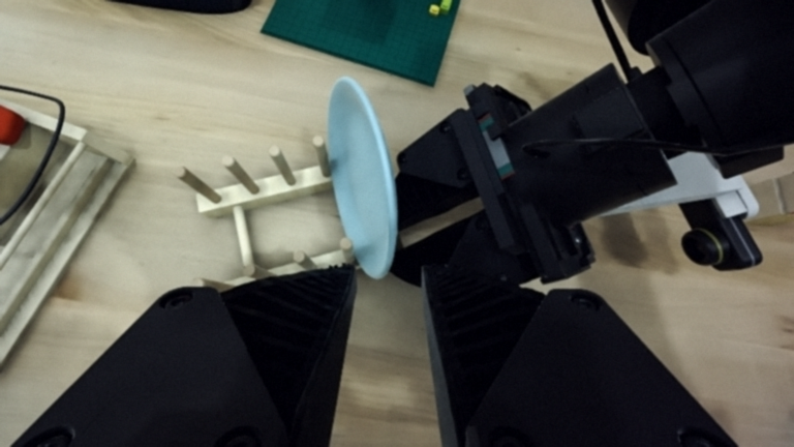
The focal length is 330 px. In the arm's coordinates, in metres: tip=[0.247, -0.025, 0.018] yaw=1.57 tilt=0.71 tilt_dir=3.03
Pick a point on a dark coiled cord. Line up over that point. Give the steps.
Dark coiled cord: pixel (60, 120)
Where the gripper would land: (383, 274)
Offset right in the image ≈ -0.196 m
Offset up in the image ≈ 0.093 m
Image right, in the arm's axes = (cos(yaw), sin(yaw)) = (cos(1.57), sin(1.57)) = (0.001, 1.000)
Image up, in the arm's axes = (-sin(yaw), cos(yaw)) = (-1.000, 0.001)
Move = offset right × image right + offset up × image up = -0.196 × (0.001, 1.000) + 0.093 × (-1.000, 0.001) = (-0.093, -0.196) m
New position = tip + move = (0.247, -0.025) + (-0.093, -0.196) = (0.154, -0.221) m
Length of the move = √((-0.093)² + (-0.196)²) = 0.217 m
Lined up before the move (within 0.02 m)? 0.217 ≥ 0.02, so no
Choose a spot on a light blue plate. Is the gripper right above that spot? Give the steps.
Light blue plate: pixel (369, 174)
Where the gripper would land: (383, 274)
Offset right in the image ≈ -0.008 m
Offset up in the image ≈ 0.055 m
Image right, in the arm's axes = (cos(yaw), sin(yaw)) = (cos(1.57), sin(1.57)) = (0.001, 1.000)
Image up, in the arm's axes = (-sin(yaw), cos(yaw)) = (-1.000, 0.001)
Move = offset right × image right + offset up × image up = -0.008 × (0.001, 1.000) + 0.055 × (-1.000, 0.001) = (-0.055, -0.008) m
New position = tip + move = (0.247, -0.025) + (-0.055, -0.008) = (0.192, -0.033) m
Length of the move = √((-0.055)² + (-0.008)²) = 0.056 m
Lined up (within 0.02 m)? 0.056 ≥ 0.02, so no
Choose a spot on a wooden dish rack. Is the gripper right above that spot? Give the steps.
Wooden dish rack: pixel (309, 180)
Where the gripper would land: (383, 274)
Offset right in the image ≈ -0.052 m
Offset up in the image ≈ 0.074 m
Image right, in the arm's axes = (cos(yaw), sin(yaw)) = (cos(1.57), sin(1.57)) = (0.001, 1.000)
Image up, in the arm's axes = (-sin(yaw), cos(yaw)) = (-1.000, 0.001)
Move = offset right × image right + offset up × image up = -0.052 × (0.001, 1.000) + 0.074 × (-1.000, 0.001) = (-0.074, -0.052) m
New position = tip + move = (0.247, -0.025) + (-0.074, -0.052) = (0.173, -0.077) m
Length of the move = √((-0.074)² + (-0.052)²) = 0.090 m
Lined up (within 0.02 m)? 0.090 ≥ 0.02, so no
